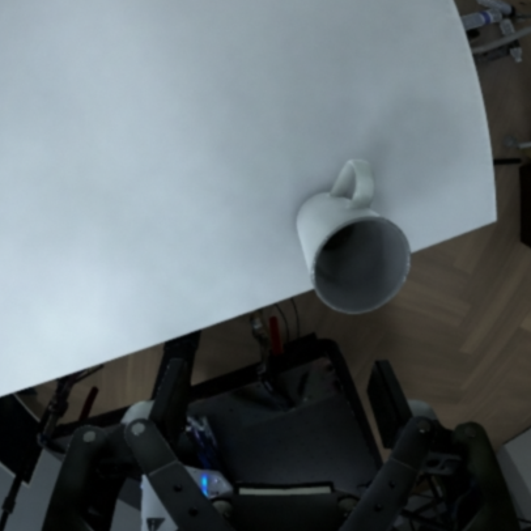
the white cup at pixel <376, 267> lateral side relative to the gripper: Right.
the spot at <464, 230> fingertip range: 36 centimetres.
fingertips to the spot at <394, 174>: 28 centimetres.
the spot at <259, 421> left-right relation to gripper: Left.
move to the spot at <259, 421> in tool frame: Left: 2 centimetres, down: 30 centimetres, forward: 19 centimetres.
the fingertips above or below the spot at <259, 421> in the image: Above.
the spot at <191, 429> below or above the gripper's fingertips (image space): Below.
